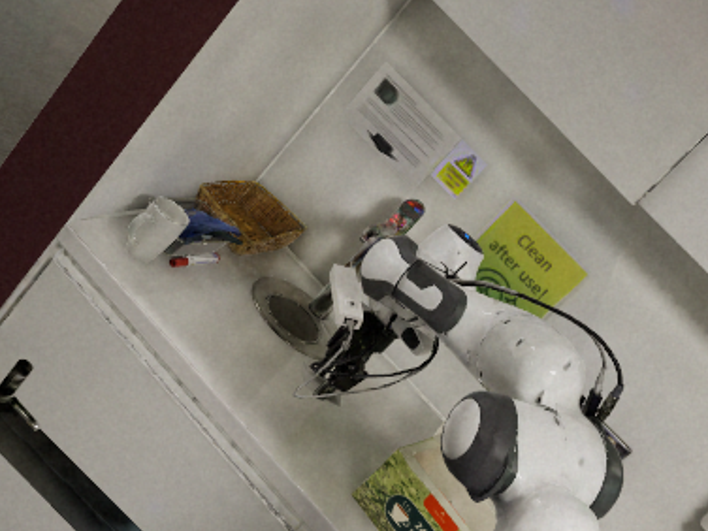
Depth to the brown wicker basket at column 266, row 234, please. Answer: 223 cm
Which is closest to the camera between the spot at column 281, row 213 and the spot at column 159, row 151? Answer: the spot at column 159, row 151
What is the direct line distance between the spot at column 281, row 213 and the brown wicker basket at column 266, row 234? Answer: 5 cm
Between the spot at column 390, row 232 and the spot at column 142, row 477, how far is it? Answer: 63 cm
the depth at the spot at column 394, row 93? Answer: 211 cm
